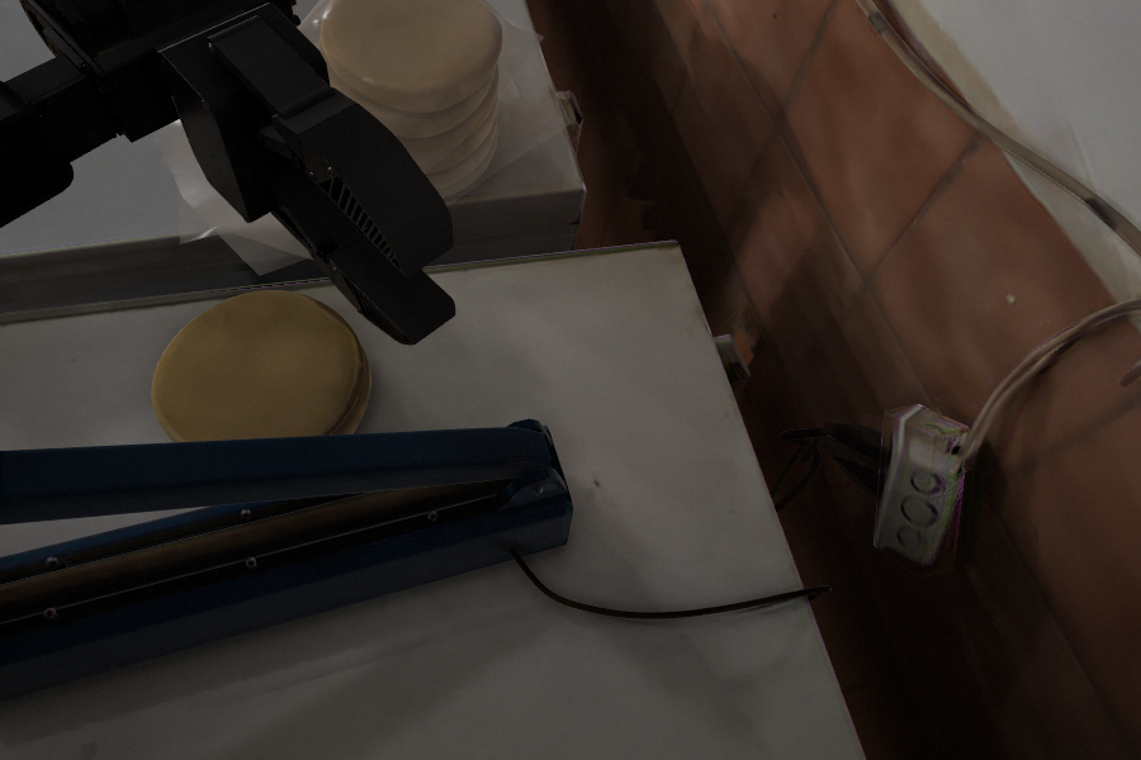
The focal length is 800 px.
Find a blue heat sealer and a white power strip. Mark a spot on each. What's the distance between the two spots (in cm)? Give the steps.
Blue heat sealer: at (132, 606), depth: about 46.1 cm
White power strip: at (913, 502), depth: about 60.0 cm
Offset across the image: about 51.7 cm
Depth offset = 60.0 - 46.1 = 13.9 cm
Total distance = sqrt(offset across the image^2 + depth offset^2) = sqrt(51.7^2 + 13.9^2) = 53.5 cm
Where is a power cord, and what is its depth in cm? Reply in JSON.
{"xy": [525, 568], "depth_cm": 53.1}
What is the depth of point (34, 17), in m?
0.390
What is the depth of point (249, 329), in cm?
59.9
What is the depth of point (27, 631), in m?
0.449
